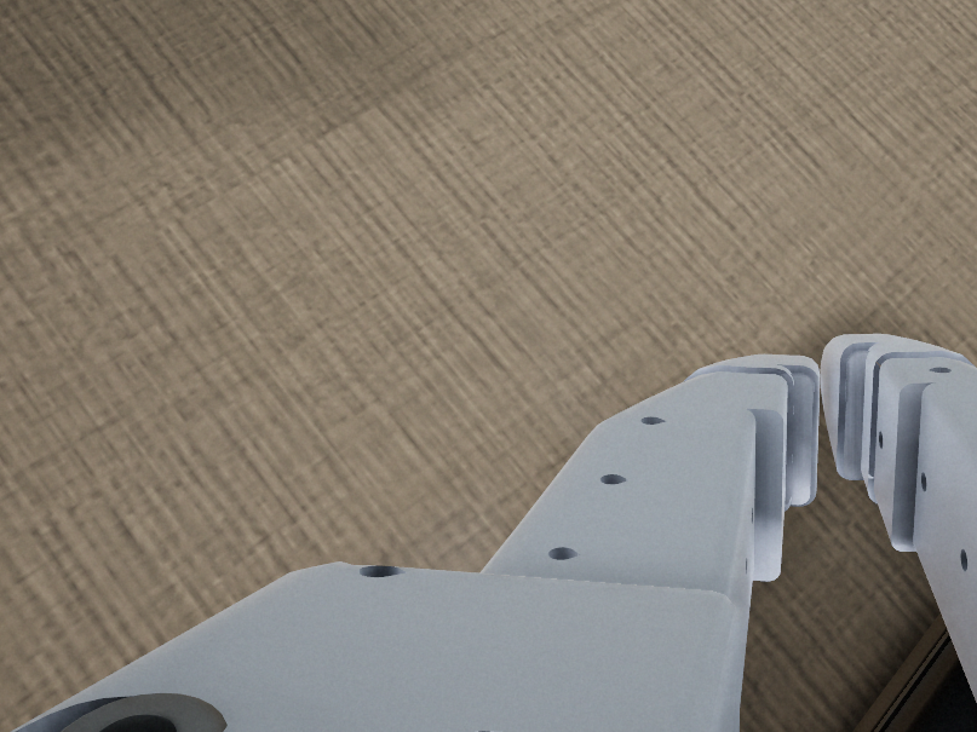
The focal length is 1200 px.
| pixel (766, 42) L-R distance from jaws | 1.7cm right |
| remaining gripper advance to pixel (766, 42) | 7.7cm |
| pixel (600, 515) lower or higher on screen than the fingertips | lower |
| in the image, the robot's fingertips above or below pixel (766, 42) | below |
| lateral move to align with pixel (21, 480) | 6.8cm left |
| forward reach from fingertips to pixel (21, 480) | 1.3cm |
